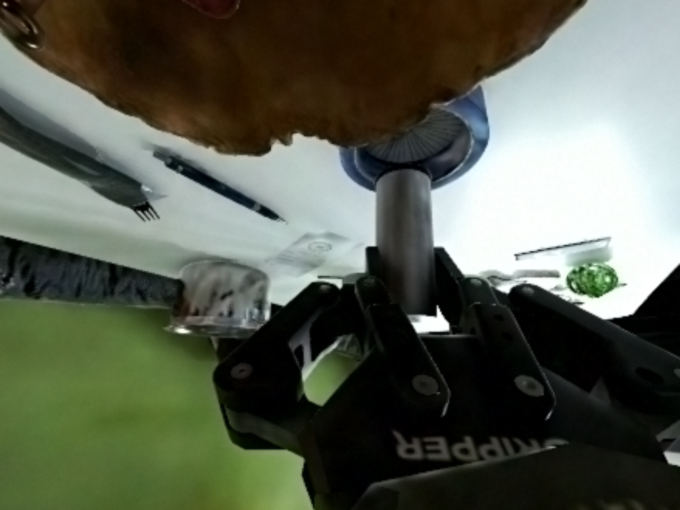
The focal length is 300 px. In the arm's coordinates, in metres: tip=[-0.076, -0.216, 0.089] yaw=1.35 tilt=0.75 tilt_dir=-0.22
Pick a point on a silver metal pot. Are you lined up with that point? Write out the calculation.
Silver metal pot: pixel (237, 307)
Going straight down, the gripper lands at: (398, 201)
Error right in the picture ≈ -0.197 m
Error up in the picture ≈ -0.294 m
Picture right, in the arm's axes = (cos(yaw), sin(yaw)) = (cos(1.35), sin(1.35)) = (0.219, 0.976)
Picture up, in the arm's axes = (-sin(yaw), cos(yaw)) = (-0.976, 0.219)
Move = error right × picture right + error up × picture up = -0.197 × (0.219, 0.976) + (-0.294) × (-0.976, 0.219) = (0.244, -0.257) m
Target = tip + move = (-0.076, -0.216) + (0.244, -0.257) = (0.168, -0.473) m
Distance to move = √(0.244² + (-0.257)²) = 0.354 m
Lined up (within 0.02 m)? 0.354 ≥ 0.02, so no
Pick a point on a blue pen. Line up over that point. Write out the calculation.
Blue pen: pixel (225, 191)
Going straight down, the gripper lands at: (398, 201)
Error right in the picture ≈ -0.145 m
Error up in the picture ≈ -0.085 m (measured parallel to the ground, though from here the point appears above the landing spot)
Picture right, in the arm's axes = (cos(yaw), sin(yaw)) = (cos(1.35), sin(1.35)) = (0.219, 0.976)
Picture up, in the arm's axes = (-sin(yaw), cos(yaw)) = (-0.976, 0.219)
Move = error right × picture right + error up × picture up = -0.145 × (0.219, 0.976) + (-0.085) × (-0.976, 0.219) = (0.051, -0.160) m
Target = tip + move = (-0.076, -0.216) + (0.051, -0.160) = (-0.025, -0.376) m
Distance to move = √(0.051² + (-0.160)²) = 0.168 m
Already lined up (within 0.02 m)? 0.168 ≥ 0.02, so no
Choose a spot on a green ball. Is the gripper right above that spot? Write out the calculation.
Green ball: pixel (587, 284)
Going straight down, the gripper lands at: (398, 201)
Error right in the picture ≈ 0.341 m
Error up in the picture ≈ -0.283 m
Picture right, in the arm's axes = (cos(yaw), sin(yaw)) = (cos(1.35), sin(1.35)) = (0.219, 0.976)
Picture up, in the arm's axes = (-sin(yaw), cos(yaw)) = (-0.976, 0.219)
Move = error right × picture right + error up × picture up = 0.341 × (0.219, 0.976) + (-0.283) × (-0.976, 0.219) = (0.351, 0.271) m
Target = tip + move = (-0.076, -0.216) + (0.351, 0.271) = (0.275, 0.055) m
Distance to move = √(0.351² + 0.271²) = 0.443 m
Lined up (within 0.02 m)? 0.443 ≥ 0.02, so no
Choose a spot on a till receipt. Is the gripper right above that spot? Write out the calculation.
Till receipt: pixel (299, 258)
Going straight down, the gripper lands at: (398, 201)
Error right in the picture ≈ -0.102 m
Error up in the picture ≈ -0.275 m
Picture right, in the arm's axes = (cos(yaw), sin(yaw)) = (cos(1.35), sin(1.35)) = (0.219, 0.976)
Picture up, in the arm's axes = (-sin(yaw), cos(yaw)) = (-0.976, 0.219)
Move = error right × picture right + error up × picture up = -0.102 × (0.219, 0.976) + (-0.275) × (-0.976, 0.219) = (0.246, -0.160) m
Target = tip + move = (-0.076, -0.216) + (0.246, -0.160) = (0.170, -0.376) m
Distance to move = √(0.246² + (-0.160)²) = 0.293 m
Lined up (within 0.02 m)? 0.293 ≥ 0.02, so no
